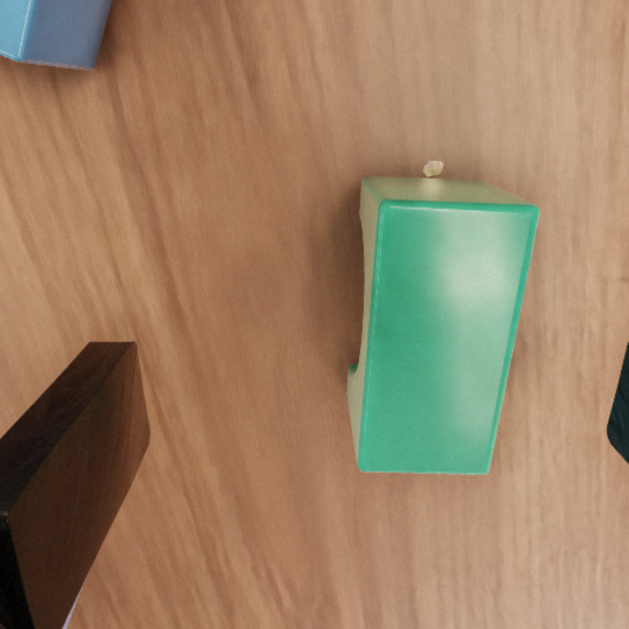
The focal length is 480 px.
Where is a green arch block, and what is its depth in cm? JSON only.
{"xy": [439, 233], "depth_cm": 8.7}
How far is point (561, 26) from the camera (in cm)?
10.3
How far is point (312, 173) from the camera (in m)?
0.113
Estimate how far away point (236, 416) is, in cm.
13.5
